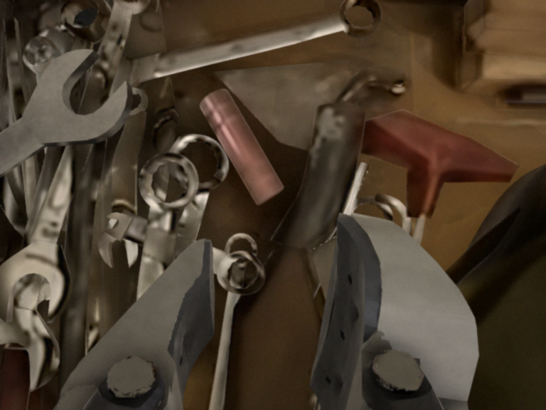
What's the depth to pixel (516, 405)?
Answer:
roughly 21.6 cm
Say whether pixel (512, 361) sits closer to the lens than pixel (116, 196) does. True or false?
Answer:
true
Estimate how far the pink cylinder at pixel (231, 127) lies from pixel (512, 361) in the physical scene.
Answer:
roughly 18.0 cm
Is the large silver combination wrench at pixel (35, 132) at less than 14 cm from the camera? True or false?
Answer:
false
